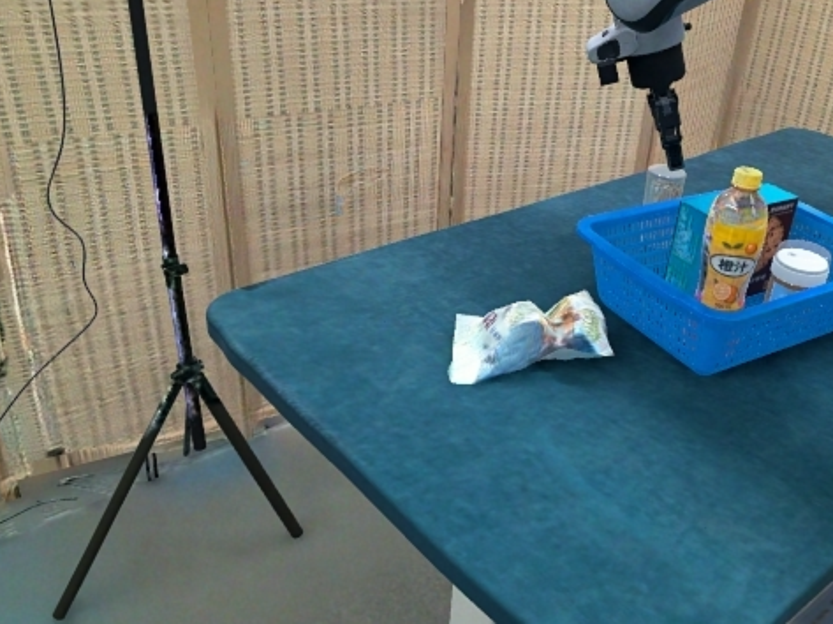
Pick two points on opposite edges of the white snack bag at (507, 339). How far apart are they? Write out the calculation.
Actual span ≈ 17.3 cm
Edge pixels: (452, 351), (605, 320)
Span in the image = √((605 - 452)² + (351 - 320)²) = 156 px
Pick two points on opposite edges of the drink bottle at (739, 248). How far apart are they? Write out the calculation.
Actual span ≈ 6.5 cm
Edge pixels: (702, 241), (760, 253)
Span in the image = √((760 - 702)² + (253 - 241)²) = 59 px
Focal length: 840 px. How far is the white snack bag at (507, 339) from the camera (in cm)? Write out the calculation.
Depth = focal length × actual span / span in the image = 840 × 17.3 / 156 = 93.2 cm
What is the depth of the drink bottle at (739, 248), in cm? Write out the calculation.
Depth = focal length × actual span / span in the image = 840 × 6.5 / 59 = 92.5 cm
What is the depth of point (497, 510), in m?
0.739
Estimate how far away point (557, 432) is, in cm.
84.1
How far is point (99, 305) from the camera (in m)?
1.604
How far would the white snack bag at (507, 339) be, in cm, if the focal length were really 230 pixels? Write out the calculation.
Depth = focal length × actual span / span in the image = 230 × 17.3 / 156 = 25.5 cm
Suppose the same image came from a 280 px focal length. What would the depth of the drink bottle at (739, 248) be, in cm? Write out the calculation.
Depth = focal length × actual span / span in the image = 280 × 6.5 / 59 = 30.8 cm
